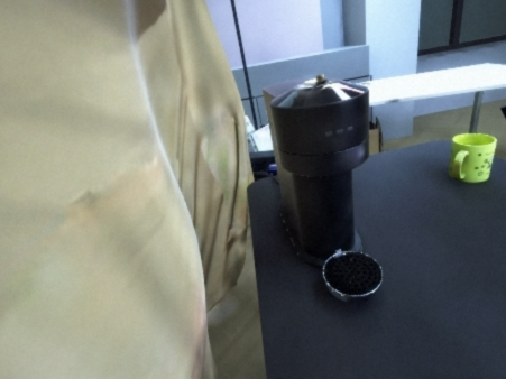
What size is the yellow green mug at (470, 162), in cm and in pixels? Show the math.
Physical span ~ 12.6 cm
Edges: (468, 182), (475, 133)
Apparent span = sqrt((475 - 468)**2 + (182 - 133)**2) = 49 px
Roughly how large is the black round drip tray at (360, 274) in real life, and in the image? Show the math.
Physical span ~ 8.7 cm
Edges: (323, 272), (382, 280)
Apparent span = sqrt((382 - 323)**2 + (280 - 272)**2) = 60 px
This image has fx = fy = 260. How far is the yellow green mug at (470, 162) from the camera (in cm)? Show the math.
Depth = focal length * physical span / apparent span = 260 * 12.6 / 49 = 66.9 cm
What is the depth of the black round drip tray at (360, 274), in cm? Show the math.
Depth = focal length * physical span / apparent span = 260 * 8.7 / 60 = 37.7 cm
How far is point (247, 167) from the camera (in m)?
1.02
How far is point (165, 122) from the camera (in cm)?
59.2
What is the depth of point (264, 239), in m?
0.57
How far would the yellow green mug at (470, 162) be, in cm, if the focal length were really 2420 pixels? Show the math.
Depth = focal length * physical span / apparent span = 2420 * 12.6 / 49 = 622.3 cm
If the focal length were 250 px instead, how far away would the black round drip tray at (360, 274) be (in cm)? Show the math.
Depth = focal length * physical span / apparent span = 250 * 8.7 / 60 = 36.2 cm
